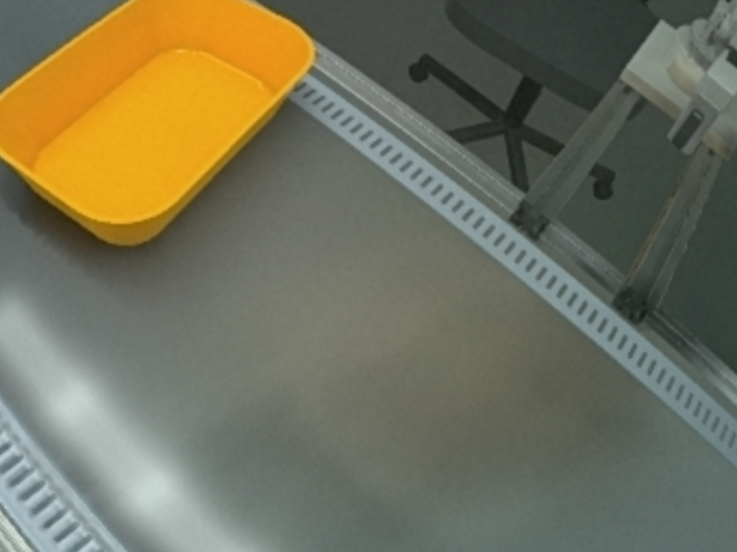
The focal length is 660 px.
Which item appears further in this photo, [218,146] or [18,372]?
[218,146]

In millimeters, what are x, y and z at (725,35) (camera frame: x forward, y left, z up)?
(494, -319, 195)

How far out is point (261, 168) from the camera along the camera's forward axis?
513 mm

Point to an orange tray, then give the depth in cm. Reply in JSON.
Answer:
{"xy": [135, 96], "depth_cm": 50.9}

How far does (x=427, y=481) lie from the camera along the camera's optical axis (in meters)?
0.417

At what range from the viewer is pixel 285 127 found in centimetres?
54.2

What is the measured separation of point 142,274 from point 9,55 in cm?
27.2

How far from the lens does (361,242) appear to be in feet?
1.639

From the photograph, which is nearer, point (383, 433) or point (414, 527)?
point (414, 527)

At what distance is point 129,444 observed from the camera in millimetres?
379

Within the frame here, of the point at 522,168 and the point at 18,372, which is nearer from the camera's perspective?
the point at 18,372

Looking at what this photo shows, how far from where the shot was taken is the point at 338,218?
506 mm

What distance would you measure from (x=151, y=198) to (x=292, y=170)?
0.117 m

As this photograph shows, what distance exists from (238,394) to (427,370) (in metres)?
0.132

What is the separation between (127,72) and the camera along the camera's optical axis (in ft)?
1.667

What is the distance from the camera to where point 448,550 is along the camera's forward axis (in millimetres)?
396

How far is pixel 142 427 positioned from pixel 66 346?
76 mm

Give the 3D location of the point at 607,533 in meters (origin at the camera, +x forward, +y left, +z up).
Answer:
(0.426, -0.173, -0.182)
